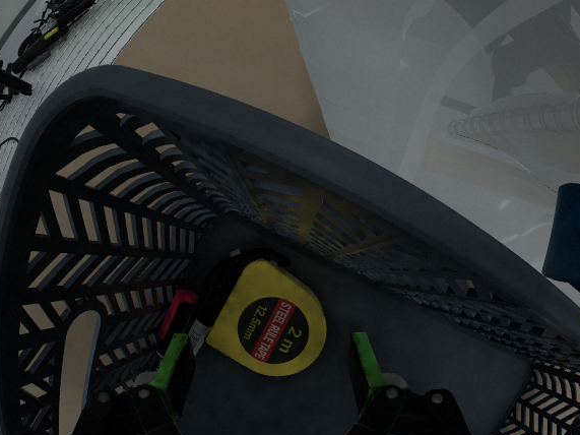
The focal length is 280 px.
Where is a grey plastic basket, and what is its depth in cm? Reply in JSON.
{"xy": [318, 196], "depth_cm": 4.7}
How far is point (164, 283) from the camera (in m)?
0.137
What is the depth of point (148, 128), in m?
0.166
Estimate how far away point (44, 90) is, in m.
0.304
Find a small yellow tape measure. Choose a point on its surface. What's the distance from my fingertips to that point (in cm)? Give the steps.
Where the fingertips would meet: at (270, 335), depth ≈ 14.5 cm
Small yellow tape measure: at (266, 329), depth ≈ 13.9 cm
Forward = object depth - fingertip depth = 13.9 - 14.5 = -0.6 cm
Right of the fingertips ≈ -0.2 cm
Down from the fingertips ≈ -0.5 cm
Straight-line distance = √(forward² + right² + down²) = √((-0.6)² + (-0.2)² + (-0.5)²) = 0.8 cm
